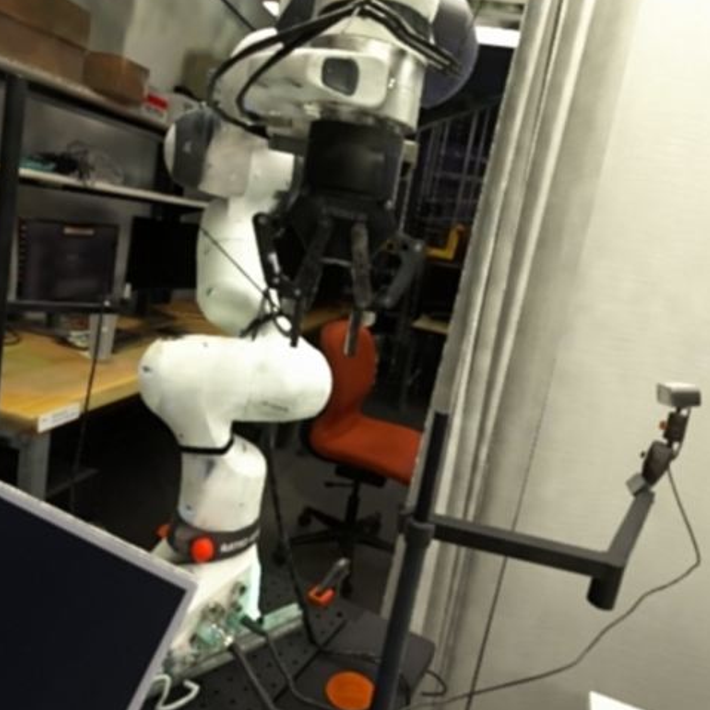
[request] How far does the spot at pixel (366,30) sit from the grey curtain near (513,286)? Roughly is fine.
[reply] 35 in.
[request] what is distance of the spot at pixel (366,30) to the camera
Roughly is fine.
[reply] 15 in.
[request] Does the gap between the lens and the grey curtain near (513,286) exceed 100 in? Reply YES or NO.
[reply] NO.
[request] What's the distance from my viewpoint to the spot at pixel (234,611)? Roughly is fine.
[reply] 32 in.
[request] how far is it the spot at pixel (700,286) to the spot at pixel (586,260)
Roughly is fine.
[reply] 9 in.
